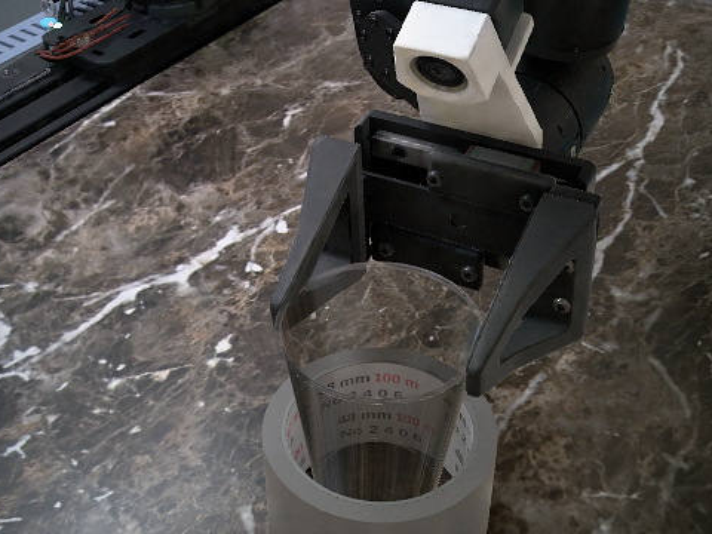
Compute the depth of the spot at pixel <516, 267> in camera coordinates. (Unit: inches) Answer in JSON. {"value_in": 16.4}
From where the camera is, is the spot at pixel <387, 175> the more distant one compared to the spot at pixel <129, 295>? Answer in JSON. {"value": false}
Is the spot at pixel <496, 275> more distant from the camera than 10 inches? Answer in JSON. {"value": true}
